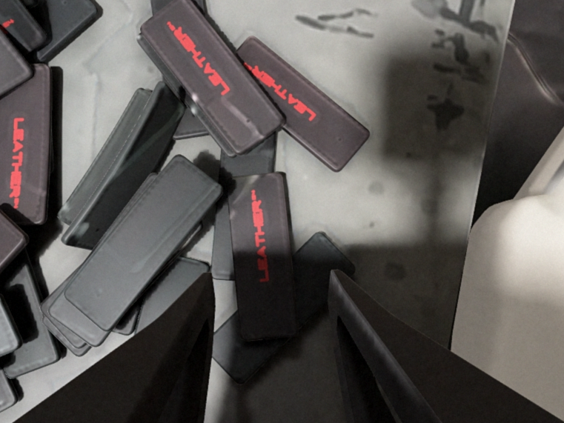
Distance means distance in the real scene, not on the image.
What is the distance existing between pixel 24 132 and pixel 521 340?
0.315 m

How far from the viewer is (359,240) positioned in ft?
0.478

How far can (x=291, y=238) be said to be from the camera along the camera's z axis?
144 mm

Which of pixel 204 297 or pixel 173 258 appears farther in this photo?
pixel 173 258

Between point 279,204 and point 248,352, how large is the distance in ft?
0.192

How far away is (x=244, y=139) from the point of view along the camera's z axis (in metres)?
0.138

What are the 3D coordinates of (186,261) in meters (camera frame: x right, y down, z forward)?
(-0.038, 0.020, 0.139)

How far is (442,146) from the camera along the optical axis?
153 mm

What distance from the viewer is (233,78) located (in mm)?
140

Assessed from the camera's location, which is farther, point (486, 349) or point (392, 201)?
point (486, 349)

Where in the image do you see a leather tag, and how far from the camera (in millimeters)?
[274, 274], 136 millimeters

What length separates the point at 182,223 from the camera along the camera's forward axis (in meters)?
0.123

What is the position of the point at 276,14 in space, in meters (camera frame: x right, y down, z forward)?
(-0.003, -0.083, 0.156)

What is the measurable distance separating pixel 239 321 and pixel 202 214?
0.044 metres

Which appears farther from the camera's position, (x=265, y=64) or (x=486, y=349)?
(x=486, y=349)

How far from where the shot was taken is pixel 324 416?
13.6 cm

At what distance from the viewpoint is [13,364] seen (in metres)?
0.128

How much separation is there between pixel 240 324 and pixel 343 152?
0.079 m
